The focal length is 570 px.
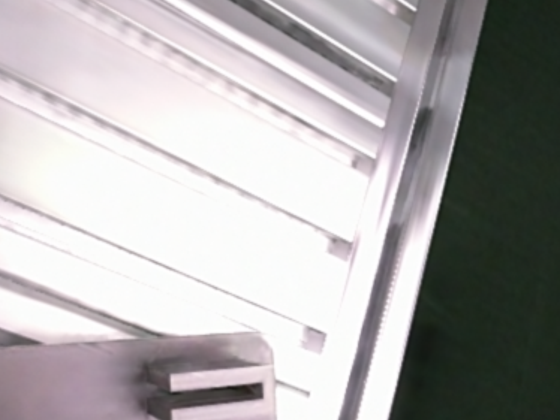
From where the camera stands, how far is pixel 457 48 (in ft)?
0.965

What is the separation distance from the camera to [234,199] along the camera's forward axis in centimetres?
23.3

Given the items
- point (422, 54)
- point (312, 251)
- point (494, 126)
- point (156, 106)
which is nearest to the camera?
point (156, 106)

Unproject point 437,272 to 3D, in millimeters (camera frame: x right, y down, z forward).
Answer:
(365, 149, 1396)

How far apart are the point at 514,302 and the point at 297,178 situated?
141.3 cm

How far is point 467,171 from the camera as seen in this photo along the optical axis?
1.498 meters

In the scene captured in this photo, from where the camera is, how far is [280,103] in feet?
0.779

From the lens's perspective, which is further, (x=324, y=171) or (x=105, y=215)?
(x=324, y=171)

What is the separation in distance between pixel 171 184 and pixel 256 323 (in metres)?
0.067

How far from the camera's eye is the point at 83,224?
18.9 centimetres

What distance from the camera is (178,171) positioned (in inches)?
8.78

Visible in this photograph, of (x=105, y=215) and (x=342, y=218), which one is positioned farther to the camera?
(x=342, y=218)

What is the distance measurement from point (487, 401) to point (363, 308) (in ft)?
4.318

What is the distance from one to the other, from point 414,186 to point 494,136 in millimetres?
1399

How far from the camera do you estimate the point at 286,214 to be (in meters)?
0.235

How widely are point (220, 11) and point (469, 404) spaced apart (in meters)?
1.347

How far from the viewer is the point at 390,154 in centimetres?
26.2

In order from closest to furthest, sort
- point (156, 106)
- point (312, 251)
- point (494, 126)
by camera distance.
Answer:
point (156, 106) < point (312, 251) < point (494, 126)

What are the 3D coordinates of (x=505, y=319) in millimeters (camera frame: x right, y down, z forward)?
(546, 270, 1481)

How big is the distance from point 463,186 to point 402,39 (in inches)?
49.89

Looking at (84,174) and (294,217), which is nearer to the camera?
(84,174)

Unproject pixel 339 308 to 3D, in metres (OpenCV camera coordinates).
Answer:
(0.023, 0.040, 0.236)

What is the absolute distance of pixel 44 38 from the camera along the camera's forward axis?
19.2 cm
